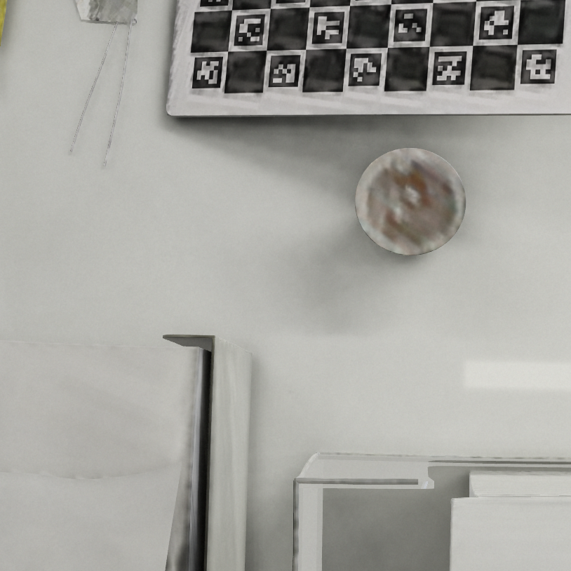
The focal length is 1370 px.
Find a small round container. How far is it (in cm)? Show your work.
Position in the image: (419, 210)
Edge pixels: (354, 201), (465, 201)
Span in pixels = 465 - 354 = 111 px
Physical span ≈ 4.9 cm
Depth = focal length · physical span / span in pixels = 1370 · 4.9 / 111 = 60.5 cm
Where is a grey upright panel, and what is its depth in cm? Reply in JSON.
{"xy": [227, 363], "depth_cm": 56.7}
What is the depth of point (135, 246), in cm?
65.0
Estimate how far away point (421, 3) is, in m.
0.610
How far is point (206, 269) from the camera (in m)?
0.647
